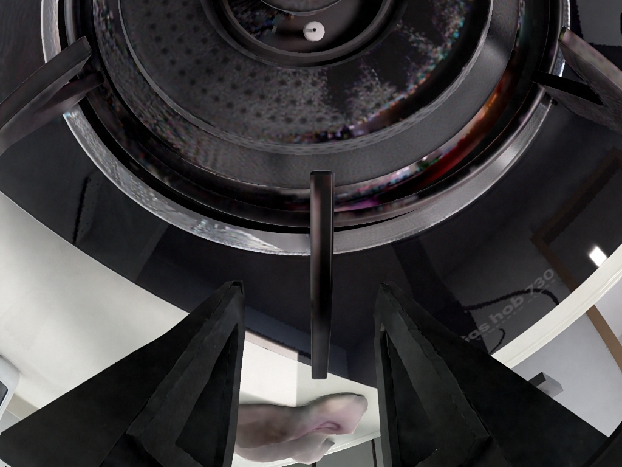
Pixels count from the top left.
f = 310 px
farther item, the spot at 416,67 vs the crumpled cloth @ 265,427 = the crumpled cloth @ 265,427
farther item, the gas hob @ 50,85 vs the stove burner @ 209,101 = the stove burner
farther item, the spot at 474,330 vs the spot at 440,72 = the spot at 474,330
